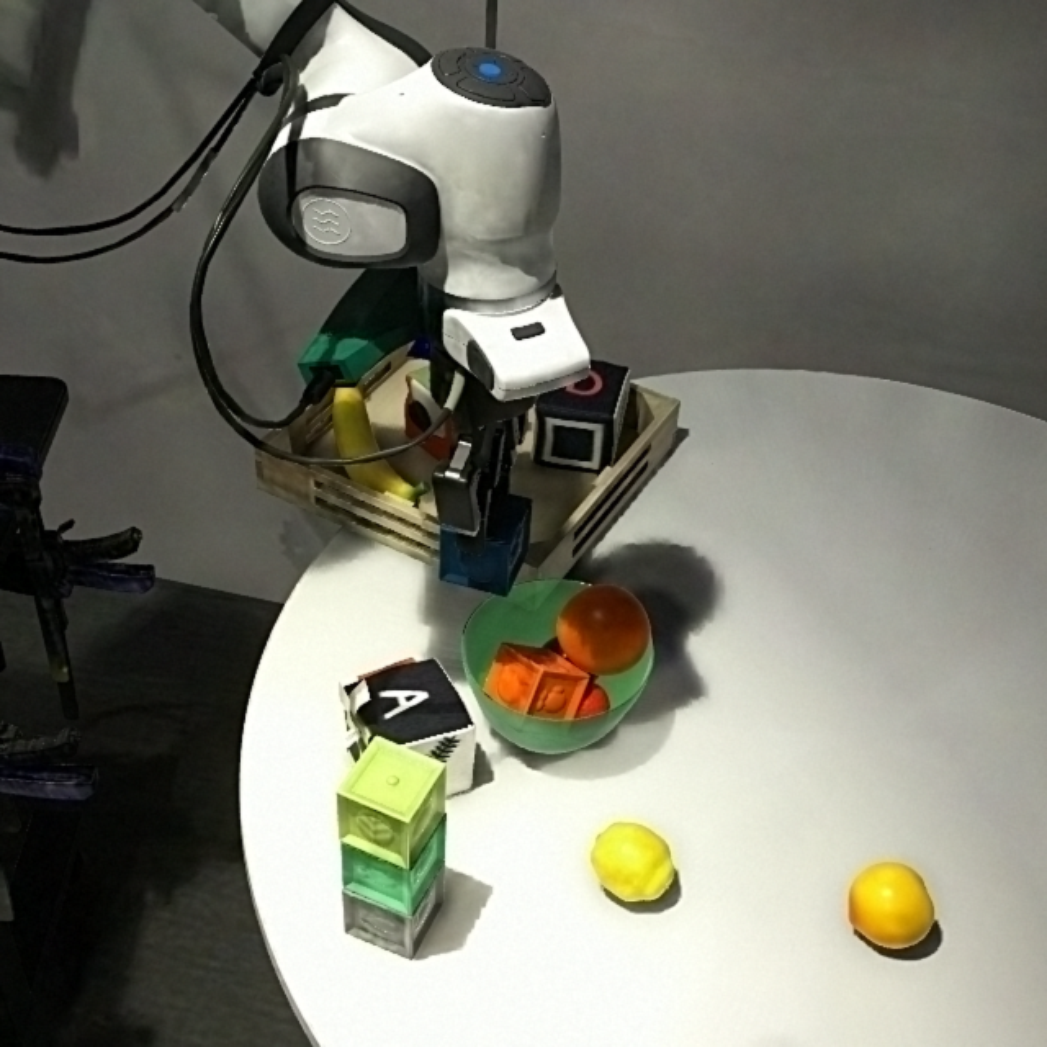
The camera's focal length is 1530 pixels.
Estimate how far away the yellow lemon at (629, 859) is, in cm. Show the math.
Actual size: about 6.3 cm
Edges: (597, 836), (668, 887)
Apparent size = sqrt((668 - 597)^2 + (887 - 836)^2) = 87 px
Depth = focal length * actual size / apparent size = 1530 * 6.3 / 87 = 110.8 cm
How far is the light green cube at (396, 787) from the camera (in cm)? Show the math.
Actual size: about 7.4 cm
Edges: (368, 853), (412, 751)
Apparent size = sqrt((412 - 368)^2 + (853 - 751)^2) = 111 px
Depth = focal length * actual size / apparent size = 1530 * 7.4 / 111 = 102.0 cm
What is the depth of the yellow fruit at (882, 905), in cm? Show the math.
Actual size: about 6.0 cm
Edges: (847, 905), (934, 905)
Apparent size = 934 - 847 = 87 px
Depth = focal length * actual size / apparent size = 1530 * 6.0 / 87 = 105.5 cm
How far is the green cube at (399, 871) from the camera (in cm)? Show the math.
Actual size: about 7.2 cm
Edges: (343, 886), (444, 860)
Apparent size = sqrt((444 - 343)^2 + (886 - 860)^2) = 104 px
Depth = focal length * actual size / apparent size = 1530 * 7.2 / 104 = 105.9 cm
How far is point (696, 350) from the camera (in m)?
1.86
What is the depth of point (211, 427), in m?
2.15
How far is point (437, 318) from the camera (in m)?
0.96
